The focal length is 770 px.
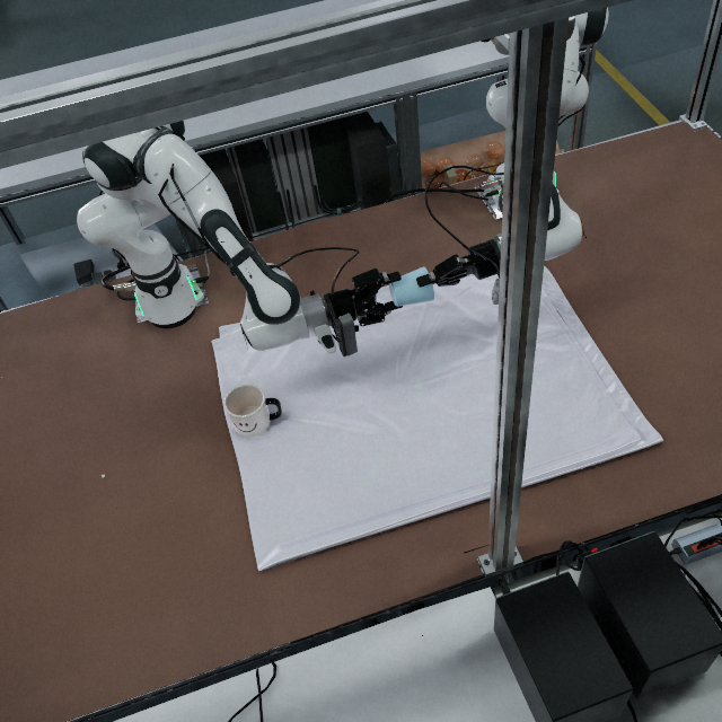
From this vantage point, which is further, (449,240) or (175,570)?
(449,240)

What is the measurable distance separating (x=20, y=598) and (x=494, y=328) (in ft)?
4.080

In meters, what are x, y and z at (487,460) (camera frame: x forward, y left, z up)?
(1.709, -0.280, -0.220)

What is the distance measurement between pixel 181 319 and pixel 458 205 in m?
0.869

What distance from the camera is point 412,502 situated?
1.662m

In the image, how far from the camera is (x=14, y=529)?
1729 millimetres

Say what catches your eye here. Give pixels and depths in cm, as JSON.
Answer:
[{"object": "blue cup", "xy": [405, 288], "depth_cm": 167.0}, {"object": "white mug", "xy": [251, 401], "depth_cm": 184.9}]

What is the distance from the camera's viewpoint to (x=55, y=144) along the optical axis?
2.065ft

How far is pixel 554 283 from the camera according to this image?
6.668 ft

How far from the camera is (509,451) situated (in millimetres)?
1213

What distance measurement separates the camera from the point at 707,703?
1363 mm

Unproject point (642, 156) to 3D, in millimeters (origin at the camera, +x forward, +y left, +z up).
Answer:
(2338, -850, 618)

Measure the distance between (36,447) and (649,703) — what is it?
4.736ft

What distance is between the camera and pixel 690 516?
2375 millimetres

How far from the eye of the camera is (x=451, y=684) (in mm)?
1429

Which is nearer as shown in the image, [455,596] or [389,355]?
[389,355]

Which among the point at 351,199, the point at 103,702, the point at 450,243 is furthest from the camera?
the point at 351,199

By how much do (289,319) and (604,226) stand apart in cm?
105.8
